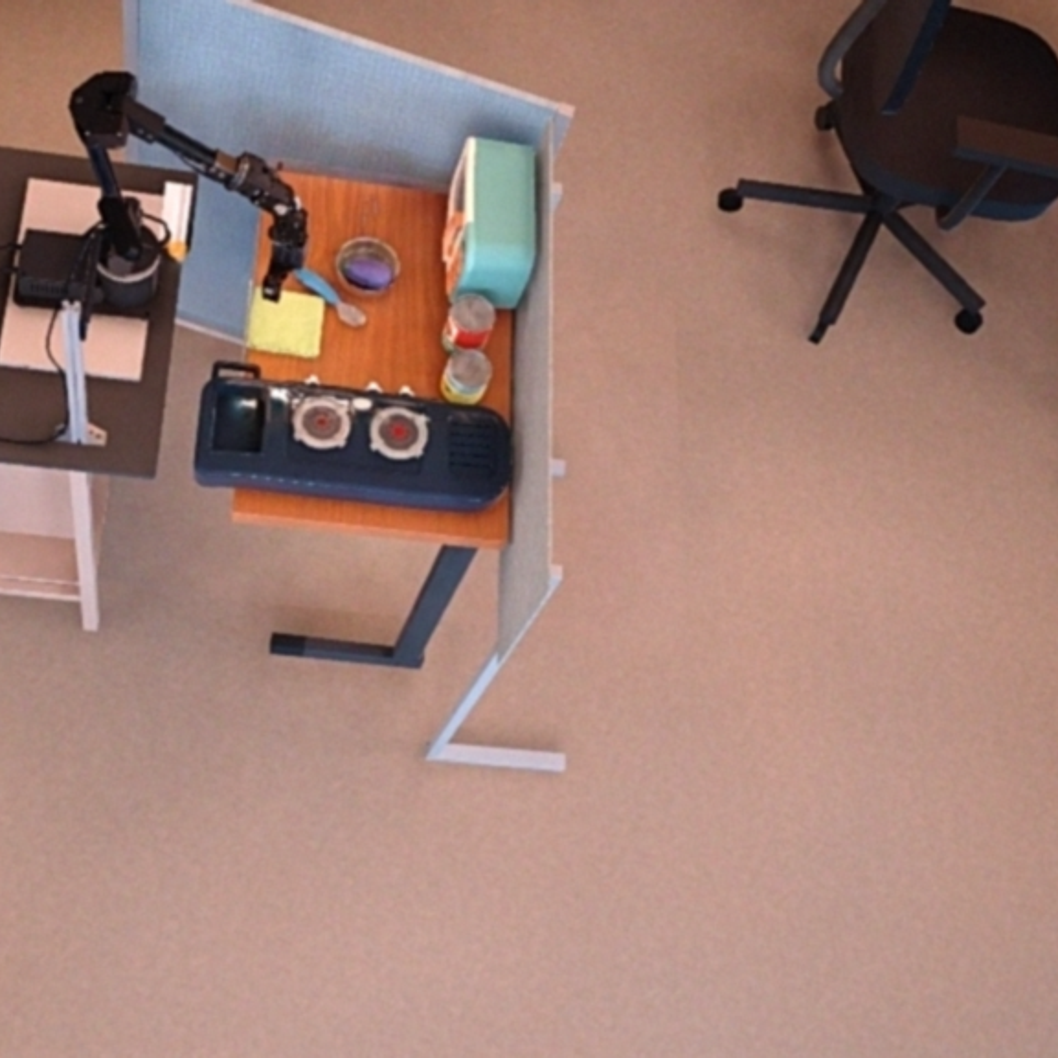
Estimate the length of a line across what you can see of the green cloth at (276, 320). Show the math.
Physical size ≈ 10.7 cm
Edge pixels: (250, 317), (321, 327)
Size in pixels = √((321 − 250)² + (327 − 317)²) = 72 px
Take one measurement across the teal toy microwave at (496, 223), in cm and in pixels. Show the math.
Physical size ≈ 13.2 cm
Edge pixels: (446, 223), (534, 223)
Size in pixels = 534 − 446 = 88 px
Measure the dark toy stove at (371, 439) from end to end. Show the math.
Physical size ≈ 44.8 cm
Edge pixels: (198, 421), (510, 455)
Size in pixels = √((510 − 198)² + (455 − 421)²) = 314 px
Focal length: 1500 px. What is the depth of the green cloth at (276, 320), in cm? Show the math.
Depth = focal length × physical size / size in pixels = 1500 × 10.7 / 72 = 222.9 cm
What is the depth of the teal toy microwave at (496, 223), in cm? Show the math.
Depth = focal length × physical size / size in pixels = 1500 × 13.2 / 88 = 225.0 cm
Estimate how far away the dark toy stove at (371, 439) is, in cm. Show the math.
Depth = focal length × physical size / size in pixels = 1500 × 44.8 / 314 = 214.0 cm
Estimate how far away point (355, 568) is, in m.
2.887
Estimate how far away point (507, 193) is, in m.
2.219
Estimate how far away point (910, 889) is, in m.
2.805
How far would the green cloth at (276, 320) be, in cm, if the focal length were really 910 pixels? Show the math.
Depth = focal length × physical size / size in pixels = 910 × 10.7 / 72 = 135.2 cm
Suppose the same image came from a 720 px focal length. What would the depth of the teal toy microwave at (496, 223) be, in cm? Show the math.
Depth = focal length × physical size / size in pixels = 720 × 13.2 / 88 = 108.0 cm
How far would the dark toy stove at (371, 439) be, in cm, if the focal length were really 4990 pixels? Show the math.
Depth = focal length × physical size / size in pixels = 4990 × 44.8 / 314 = 711.9 cm
